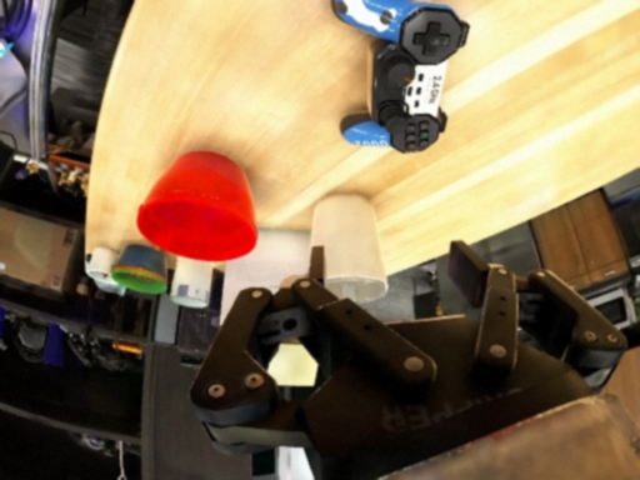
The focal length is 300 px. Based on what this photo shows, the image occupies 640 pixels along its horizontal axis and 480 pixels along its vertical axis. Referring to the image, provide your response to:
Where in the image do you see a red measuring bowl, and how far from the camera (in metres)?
(180, 218), 0.370 metres

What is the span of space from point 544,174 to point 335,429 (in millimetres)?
425

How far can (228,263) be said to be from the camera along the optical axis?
424mm

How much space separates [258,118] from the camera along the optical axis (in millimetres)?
273

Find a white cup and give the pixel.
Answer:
(346, 258)

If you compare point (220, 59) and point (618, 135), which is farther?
point (618, 135)

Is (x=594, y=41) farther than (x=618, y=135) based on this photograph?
No

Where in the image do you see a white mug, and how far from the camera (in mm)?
[190, 286], 486 mm

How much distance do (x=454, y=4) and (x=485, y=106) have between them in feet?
0.378

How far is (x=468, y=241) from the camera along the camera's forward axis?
1.657 ft

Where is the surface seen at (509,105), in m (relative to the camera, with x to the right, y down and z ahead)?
(0.190, -0.134, 0.242)

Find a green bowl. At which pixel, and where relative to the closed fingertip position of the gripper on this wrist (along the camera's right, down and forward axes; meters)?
[125, 276], offset (-0.445, 0.070, 0.376)

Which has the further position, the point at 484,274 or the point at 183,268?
the point at 183,268

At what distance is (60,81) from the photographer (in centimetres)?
103.8

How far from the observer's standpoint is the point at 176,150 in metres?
0.305

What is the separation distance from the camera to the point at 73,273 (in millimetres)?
969

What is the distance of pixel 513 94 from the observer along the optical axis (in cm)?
22.9

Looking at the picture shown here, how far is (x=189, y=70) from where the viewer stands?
21.8 cm

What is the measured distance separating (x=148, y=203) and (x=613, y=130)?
0.546 m

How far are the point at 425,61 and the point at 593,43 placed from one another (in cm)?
18.9

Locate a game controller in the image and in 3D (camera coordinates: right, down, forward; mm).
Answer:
(396, 108), at (59, -101, 212)

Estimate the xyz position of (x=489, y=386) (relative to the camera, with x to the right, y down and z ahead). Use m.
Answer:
(0.044, 0.038, 0.064)
